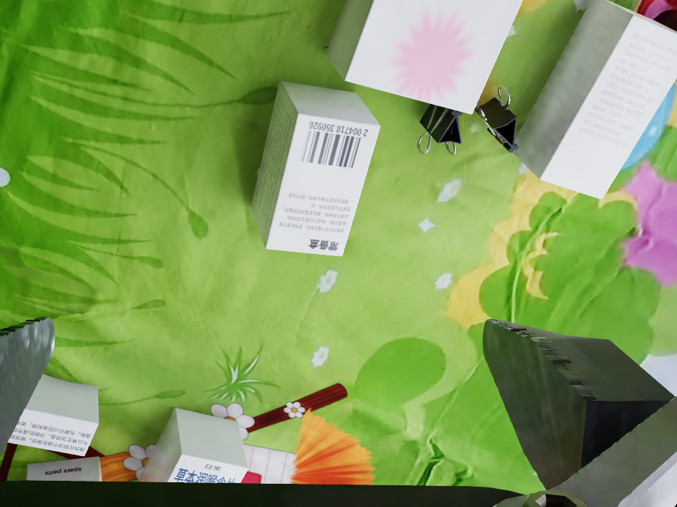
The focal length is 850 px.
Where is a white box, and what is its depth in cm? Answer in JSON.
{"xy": [580, 102], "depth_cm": 39.0}
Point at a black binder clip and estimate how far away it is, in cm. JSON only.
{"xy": [437, 129], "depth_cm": 39.8}
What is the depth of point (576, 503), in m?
0.068
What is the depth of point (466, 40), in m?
0.361
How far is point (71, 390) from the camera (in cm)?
44.4
